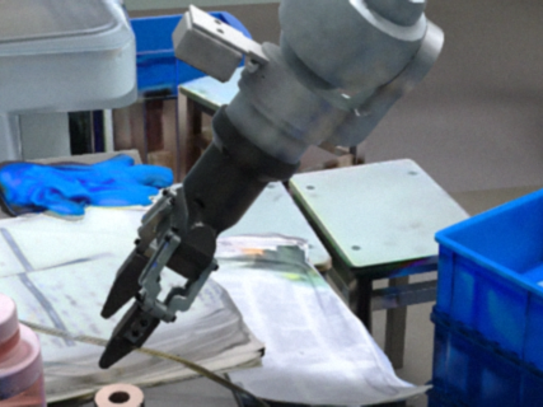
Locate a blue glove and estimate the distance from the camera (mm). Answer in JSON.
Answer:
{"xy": [56, 182], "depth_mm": 1343}

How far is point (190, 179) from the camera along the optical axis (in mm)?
860

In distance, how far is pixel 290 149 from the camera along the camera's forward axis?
2.751ft

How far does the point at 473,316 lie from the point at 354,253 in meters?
0.341

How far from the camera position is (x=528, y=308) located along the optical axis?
152.4 centimetres

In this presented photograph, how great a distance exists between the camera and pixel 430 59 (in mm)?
825

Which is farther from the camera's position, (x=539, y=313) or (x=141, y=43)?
(x=141, y=43)

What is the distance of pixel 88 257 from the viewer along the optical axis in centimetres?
121.1

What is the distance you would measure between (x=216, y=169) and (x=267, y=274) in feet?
2.068

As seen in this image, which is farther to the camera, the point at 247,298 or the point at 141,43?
the point at 141,43

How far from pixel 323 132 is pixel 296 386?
1.747 feet

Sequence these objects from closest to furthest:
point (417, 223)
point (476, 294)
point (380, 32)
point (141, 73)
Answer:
point (380, 32)
point (476, 294)
point (417, 223)
point (141, 73)

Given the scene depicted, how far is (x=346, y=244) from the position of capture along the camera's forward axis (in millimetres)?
1942

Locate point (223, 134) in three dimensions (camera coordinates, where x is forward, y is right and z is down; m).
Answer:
(0.835, -0.032, -0.047)

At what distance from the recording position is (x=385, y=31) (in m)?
0.792

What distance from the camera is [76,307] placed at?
3.717 feet

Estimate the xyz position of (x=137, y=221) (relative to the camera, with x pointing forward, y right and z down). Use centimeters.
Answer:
(131.1, -14.1, 1.9)

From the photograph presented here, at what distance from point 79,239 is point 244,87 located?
473mm
